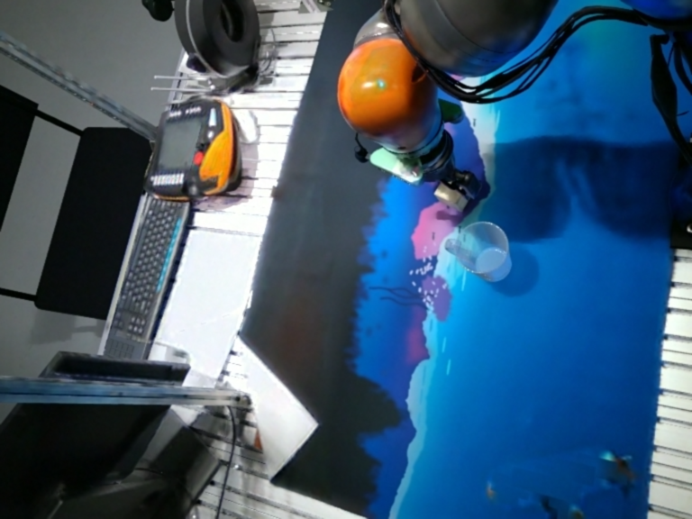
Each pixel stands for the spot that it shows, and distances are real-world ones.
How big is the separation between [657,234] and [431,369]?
18.22 inches

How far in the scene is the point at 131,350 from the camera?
4.467ft

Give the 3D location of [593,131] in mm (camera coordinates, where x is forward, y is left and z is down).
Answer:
(1083, -462, -240)

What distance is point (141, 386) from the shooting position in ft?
3.184

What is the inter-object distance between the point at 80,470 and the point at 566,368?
0.890 m

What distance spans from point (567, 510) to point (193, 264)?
0.933 m

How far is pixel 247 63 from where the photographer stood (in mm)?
1434

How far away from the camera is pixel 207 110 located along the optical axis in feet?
4.372

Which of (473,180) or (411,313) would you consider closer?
(473,180)

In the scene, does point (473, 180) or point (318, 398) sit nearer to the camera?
point (473, 180)

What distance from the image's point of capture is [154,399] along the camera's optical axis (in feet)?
3.276

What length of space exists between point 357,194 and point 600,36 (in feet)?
1.854

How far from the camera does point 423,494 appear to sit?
104.8 cm

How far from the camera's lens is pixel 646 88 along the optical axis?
3.501ft

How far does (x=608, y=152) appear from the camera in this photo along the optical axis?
106.3 centimetres

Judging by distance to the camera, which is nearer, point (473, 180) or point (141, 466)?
point (473, 180)

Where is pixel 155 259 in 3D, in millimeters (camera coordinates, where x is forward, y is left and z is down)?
(1403, 461, 1)
